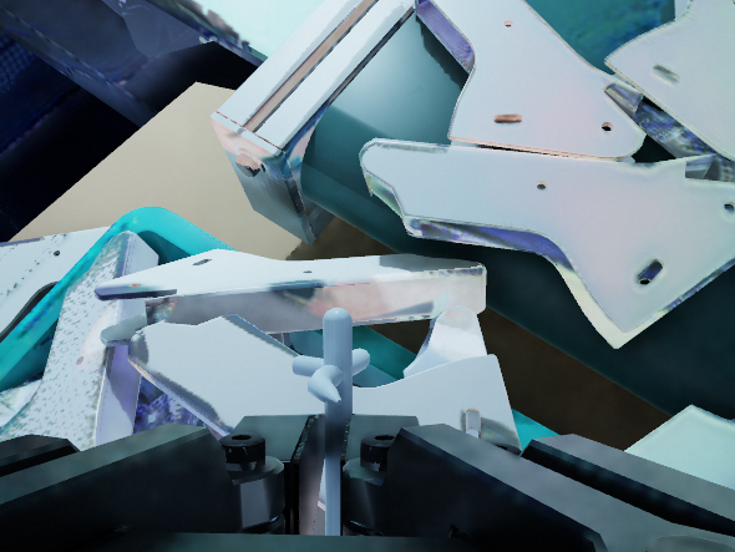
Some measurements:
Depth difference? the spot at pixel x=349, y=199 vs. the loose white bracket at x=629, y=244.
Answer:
6.7 cm.
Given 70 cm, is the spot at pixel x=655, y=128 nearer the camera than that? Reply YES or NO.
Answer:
YES.
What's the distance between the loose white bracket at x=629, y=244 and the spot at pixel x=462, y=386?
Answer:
8.4 cm.
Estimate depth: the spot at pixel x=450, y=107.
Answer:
30.3 cm.
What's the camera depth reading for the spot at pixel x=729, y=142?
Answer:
25.6 cm.
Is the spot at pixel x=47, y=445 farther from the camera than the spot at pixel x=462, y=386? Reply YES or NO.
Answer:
NO.
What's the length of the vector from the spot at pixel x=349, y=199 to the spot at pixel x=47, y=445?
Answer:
25.1 cm.
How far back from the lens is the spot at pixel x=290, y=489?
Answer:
8.9 cm.
